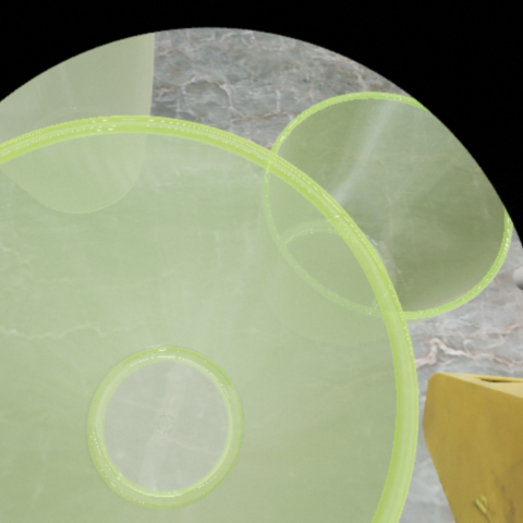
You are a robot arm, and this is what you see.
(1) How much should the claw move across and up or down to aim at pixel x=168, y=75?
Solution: Roughly 0.02 m to the left and 0.07 m up.
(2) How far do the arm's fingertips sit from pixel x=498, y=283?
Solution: Looks like 0.18 m.
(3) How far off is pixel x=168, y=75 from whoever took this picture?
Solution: Somewhere near 0.26 m.
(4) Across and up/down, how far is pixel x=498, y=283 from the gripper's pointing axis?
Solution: To center pixel x=498, y=283 on the tool axis, the gripper moves 0.13 m to the right and 0.02 m down.
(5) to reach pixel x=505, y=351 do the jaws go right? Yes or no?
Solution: yes
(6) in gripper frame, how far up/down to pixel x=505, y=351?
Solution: The up/down offset of pixel x=505, y=351 from the tool axis, in the gripper's own frame, is 0.04 m down.
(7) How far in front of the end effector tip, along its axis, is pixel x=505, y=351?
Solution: About 0.11 m.
